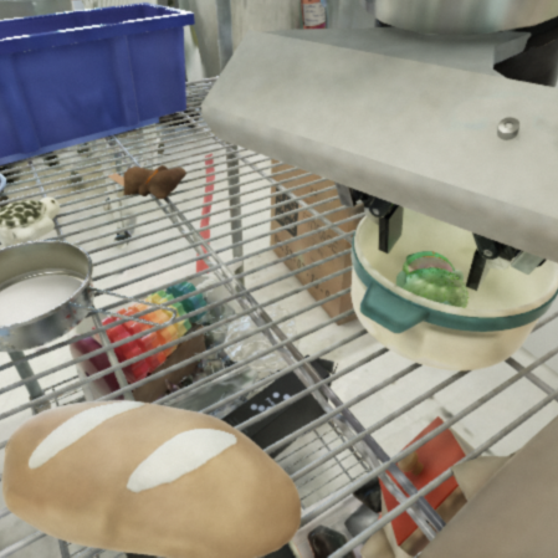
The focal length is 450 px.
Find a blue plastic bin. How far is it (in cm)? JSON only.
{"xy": [13, 68], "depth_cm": 48.7}
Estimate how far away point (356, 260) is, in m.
0.29
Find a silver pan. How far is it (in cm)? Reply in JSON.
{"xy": [29, 281], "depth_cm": 36.1}
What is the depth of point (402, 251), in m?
0.36
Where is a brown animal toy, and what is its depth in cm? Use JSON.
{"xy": [143, 178], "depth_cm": 46.9}
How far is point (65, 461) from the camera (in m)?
0.19
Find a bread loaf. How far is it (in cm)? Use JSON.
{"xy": [117, 487], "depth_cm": 18.0}
